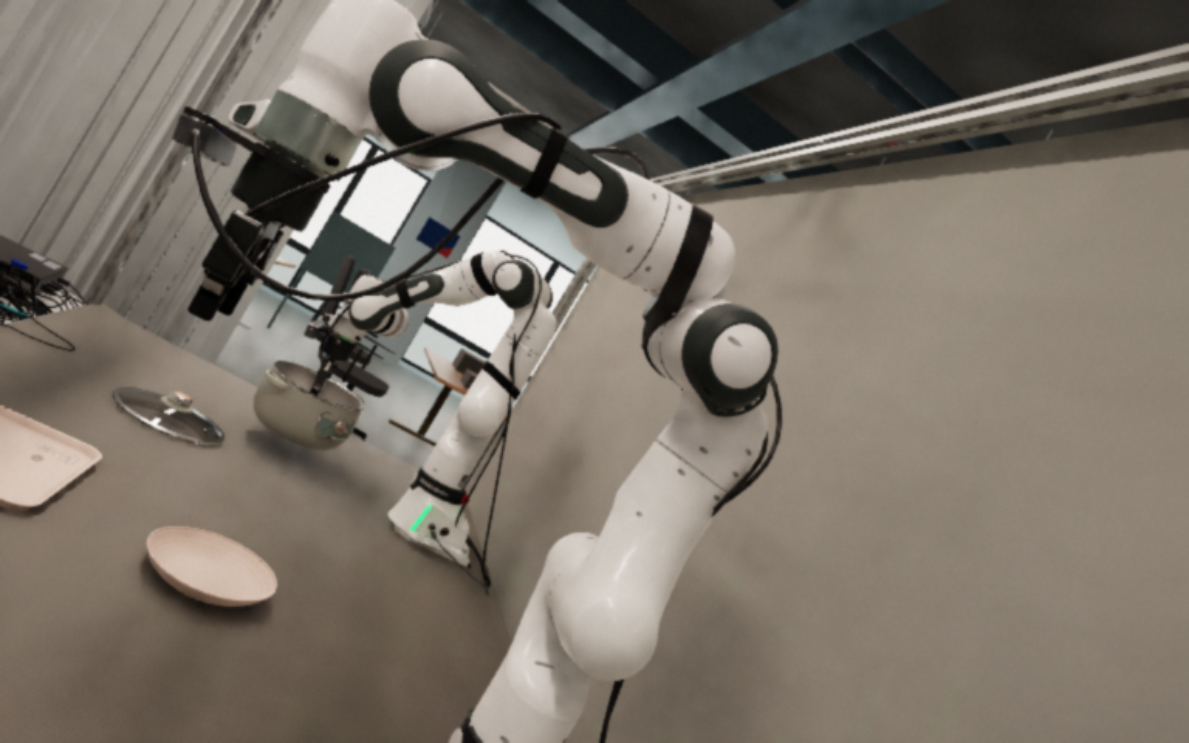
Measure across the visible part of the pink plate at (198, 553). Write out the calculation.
True size ~ 19.7 cm
Opposite edges: (147, 543), (273, 593)
Size in pixels = sqrt((273 - 147)**2 + (593 - 543)**2) = 136 px
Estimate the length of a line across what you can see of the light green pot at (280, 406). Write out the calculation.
True size ~ 24.8 cm
Opposite edges: (258, 385), (352, 429)
Size in pixels = sqrt((352 - 258)**2 + (429 - 385)**2) = 104 px
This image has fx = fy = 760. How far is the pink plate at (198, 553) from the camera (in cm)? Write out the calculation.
Depth = focal length * true size / size in pixels = 760 * 19.7 / 136 = 110.1 cm
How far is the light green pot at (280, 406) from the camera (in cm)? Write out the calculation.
Depth = focal length * true size / size in pixels = 760 * 24.8 / 104 = 181.2 cm
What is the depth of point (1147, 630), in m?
0.615
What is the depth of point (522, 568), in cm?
182.2
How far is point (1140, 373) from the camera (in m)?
0.734
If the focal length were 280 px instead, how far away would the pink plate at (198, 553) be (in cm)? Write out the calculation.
Depth = focal length * true size / size in pixels = 280 * 19.7 / 136 = 40.6 cm
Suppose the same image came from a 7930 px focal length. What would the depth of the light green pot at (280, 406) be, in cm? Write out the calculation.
Depth = focal length * true size / size in pixels = 7930 * 24.8 / 104 = 1891.0 cm
